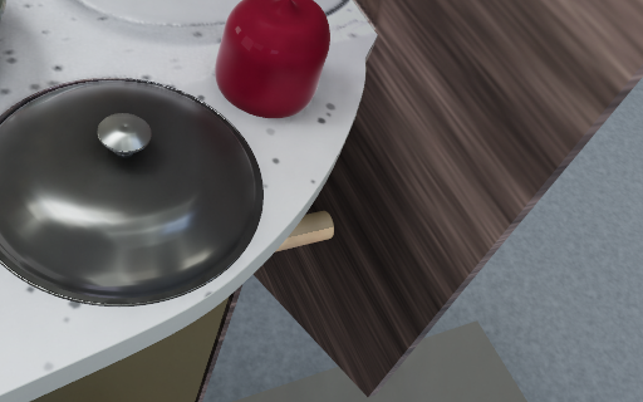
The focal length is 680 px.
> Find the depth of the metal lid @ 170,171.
The camera is separated from the metal lid @ 170,171 by 209 millimeters.
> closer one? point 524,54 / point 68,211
Comparing point 524,54 and point 68,211, the smaller distance from the camera belongs to point 68,211.
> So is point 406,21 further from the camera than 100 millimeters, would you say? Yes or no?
yes
